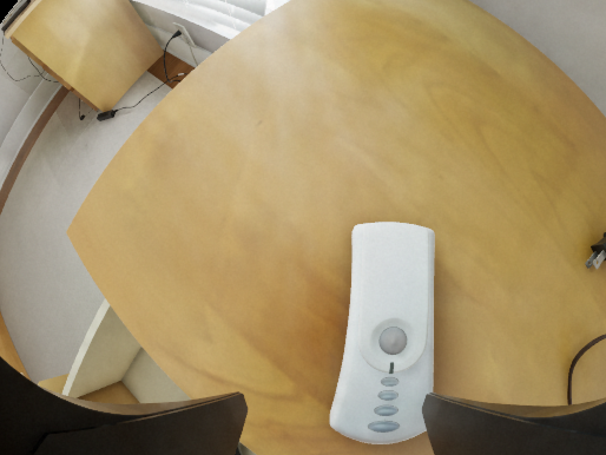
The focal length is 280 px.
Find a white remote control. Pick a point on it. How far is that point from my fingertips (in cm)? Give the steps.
Where the fingertips would meet: pixel (334, 405), depth: about 10.5 cm
White remote control: pixel (400, 310), depth: about 14.1 cm
Ahead = object depth - fingertip depth = 14.1 - 10.5 = 3.6 cm
Right of the fingertips: about 3.3 cm
Down from the fingertips: about -3.3 cm
Total distance = sqrt(ahead^2 + right^2 + down^2) = sqrt(3.6^2 + 3.3^2 + (-3.3)^2) = 5.9 cm
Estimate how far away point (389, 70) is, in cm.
19.2
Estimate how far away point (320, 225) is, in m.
0.18
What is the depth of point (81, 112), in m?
1.02
